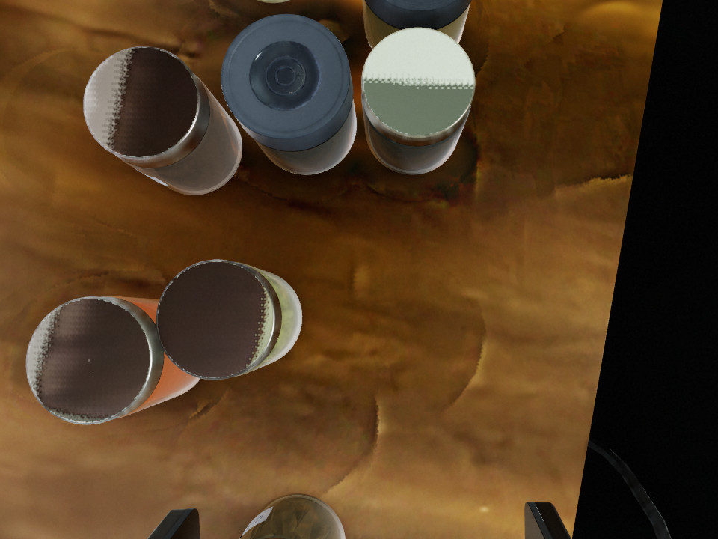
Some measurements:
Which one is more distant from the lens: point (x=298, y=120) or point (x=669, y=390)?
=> point (x=669, y=390)
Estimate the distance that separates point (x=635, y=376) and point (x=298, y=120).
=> about 980 millimeters
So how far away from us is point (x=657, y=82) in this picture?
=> about 1099 millimeters
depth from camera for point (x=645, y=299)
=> about 1059 millimeters
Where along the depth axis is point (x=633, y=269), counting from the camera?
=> about 1068 millimeters
